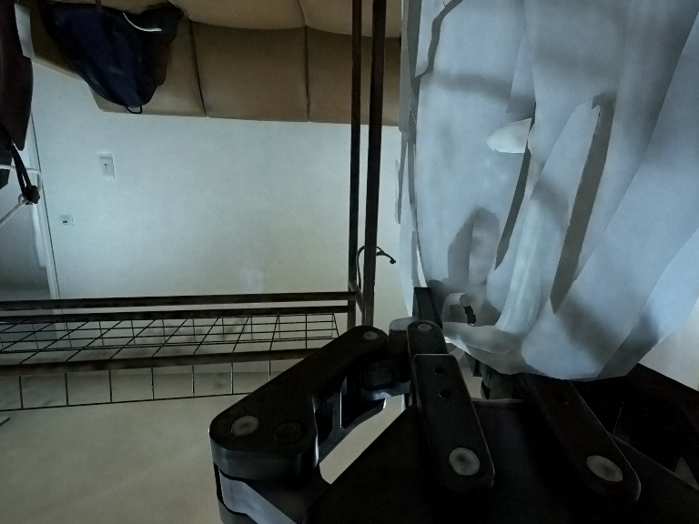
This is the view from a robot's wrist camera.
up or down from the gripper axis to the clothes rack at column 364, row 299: down
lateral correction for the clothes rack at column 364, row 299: left
